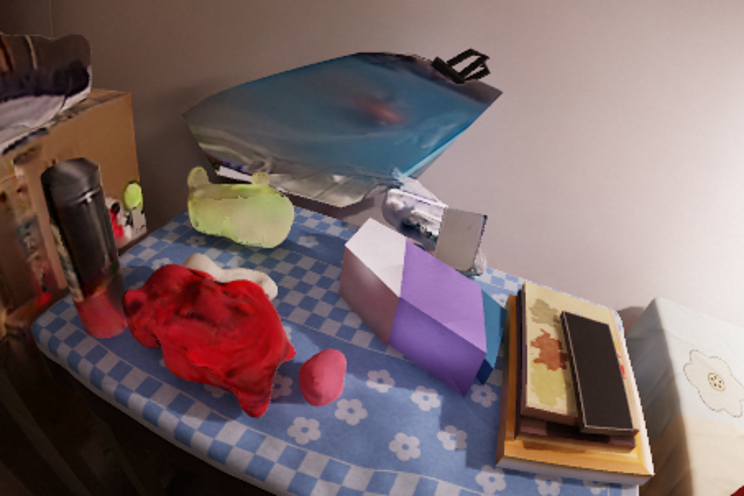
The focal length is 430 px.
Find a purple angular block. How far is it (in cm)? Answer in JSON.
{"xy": [426, 317], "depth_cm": 41.9}
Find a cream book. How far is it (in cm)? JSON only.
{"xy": [557, 403], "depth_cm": 35.2}
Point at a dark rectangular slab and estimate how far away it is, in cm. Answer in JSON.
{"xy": [587, 440], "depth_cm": 33.1}
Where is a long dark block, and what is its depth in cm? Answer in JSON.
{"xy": [600, 408], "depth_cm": 33.6}
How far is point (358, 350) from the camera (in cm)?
46.5
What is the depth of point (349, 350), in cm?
46.3
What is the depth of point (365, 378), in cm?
43.3
